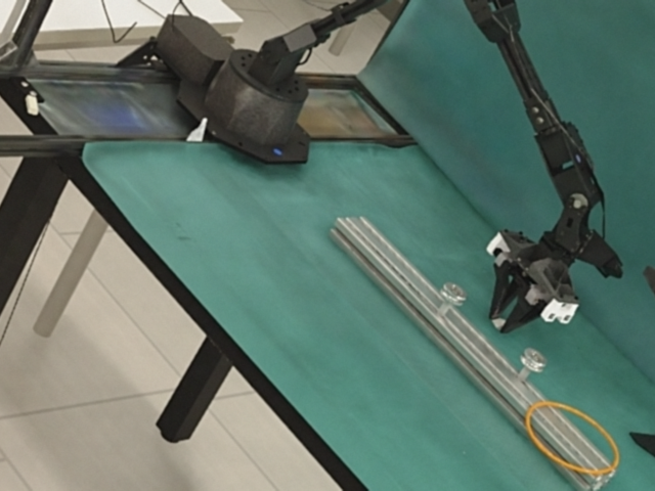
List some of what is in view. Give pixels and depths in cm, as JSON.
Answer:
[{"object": "silver aluminium rail", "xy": [397, 274], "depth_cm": 218.5}]

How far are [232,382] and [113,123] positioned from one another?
1.12m

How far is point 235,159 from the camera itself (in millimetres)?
2291

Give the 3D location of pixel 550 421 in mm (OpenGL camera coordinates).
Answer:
(277, -219, -2061)

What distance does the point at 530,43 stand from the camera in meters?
2.51

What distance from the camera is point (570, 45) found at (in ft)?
8.10

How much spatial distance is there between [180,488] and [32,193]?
0.82 m

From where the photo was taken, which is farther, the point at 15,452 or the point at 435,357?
the point at 15,452

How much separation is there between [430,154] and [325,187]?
11.49 inches

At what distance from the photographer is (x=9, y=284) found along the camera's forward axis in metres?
2.34

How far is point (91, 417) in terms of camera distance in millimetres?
2931

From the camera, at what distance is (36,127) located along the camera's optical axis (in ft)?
7.01

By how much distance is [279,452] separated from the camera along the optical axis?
10.257 feet

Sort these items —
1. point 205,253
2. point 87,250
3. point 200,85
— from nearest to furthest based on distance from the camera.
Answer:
point 205,253, point 200,85, point 87,250

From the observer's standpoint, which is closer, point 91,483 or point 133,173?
point 133,173

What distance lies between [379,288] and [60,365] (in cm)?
100.0

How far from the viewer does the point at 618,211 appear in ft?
7.97

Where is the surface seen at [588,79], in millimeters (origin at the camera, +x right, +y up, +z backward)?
(386, 246, -2451)
